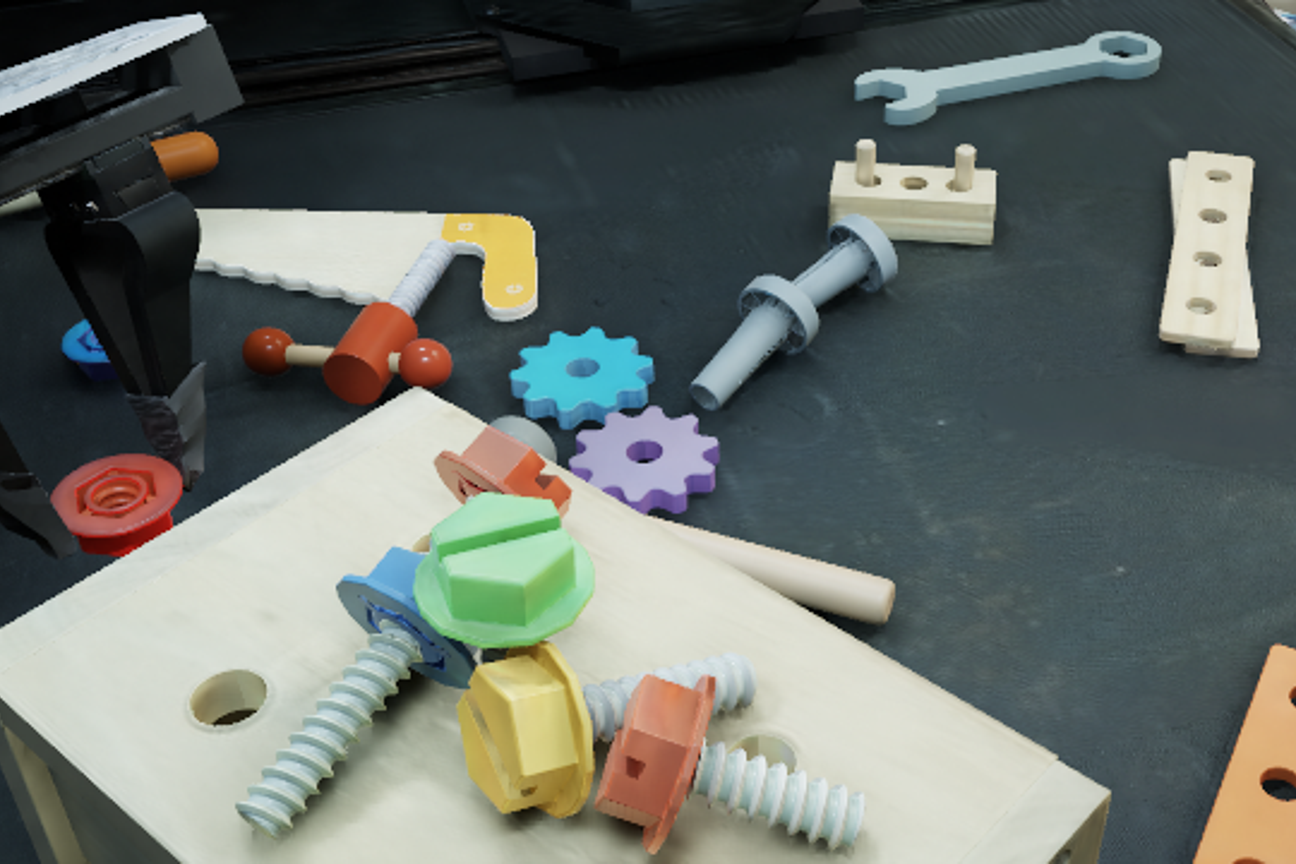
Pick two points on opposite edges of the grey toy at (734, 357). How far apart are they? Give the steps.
True size ≈ 5.9 cm
Endpoints: (693, 399), (801, 291)
Size in pixels = √((801 - 693)² + (399 - 291)²) = 153 px
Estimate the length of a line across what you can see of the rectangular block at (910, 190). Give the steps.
True size ≈ 7.1 cm
Endpoints: (830, 186), (995, 196)
Size in pixels = √((995 - 830)² + (196 - 186)²) = 165 px
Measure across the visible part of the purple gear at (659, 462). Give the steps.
True size ≈ 5.4 cm
Endpoints: (576, 441), (714, 477)
Size in pixels = √((714 - 576)² + (477 - 441)²) = 143 px
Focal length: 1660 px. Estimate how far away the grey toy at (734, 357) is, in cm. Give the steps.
Depth = focal length × true size / size in pixels = 1660 × 5.9 / 153 = 64.0 cm
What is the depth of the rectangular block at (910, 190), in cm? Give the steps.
Depth = focal length × true size / size in pixels = 1660 × 7.1 / 165 = 71.4 cm
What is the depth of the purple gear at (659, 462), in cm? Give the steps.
Depth = focal length × true size / size in pixels = 1660 × 5.4 / 143 = 62.7 cm
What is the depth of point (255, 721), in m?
0.33
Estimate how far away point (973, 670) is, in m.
0.52
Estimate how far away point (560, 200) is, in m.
0.75
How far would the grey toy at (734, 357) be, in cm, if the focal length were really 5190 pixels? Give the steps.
Depth = focal length × true size / size in pixels = 5190 × 5.9 / 153 = 200.1 cm
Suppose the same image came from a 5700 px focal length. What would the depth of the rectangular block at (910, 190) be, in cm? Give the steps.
Depth = focal length × true size / size in pixels = 5700 × 7.1 / 165 = 245.3 cm
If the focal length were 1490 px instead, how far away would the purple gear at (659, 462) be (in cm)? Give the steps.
Depth = focal length × true size / size in pixels = 1490 × 5.4 / 143 = 56.3 cm
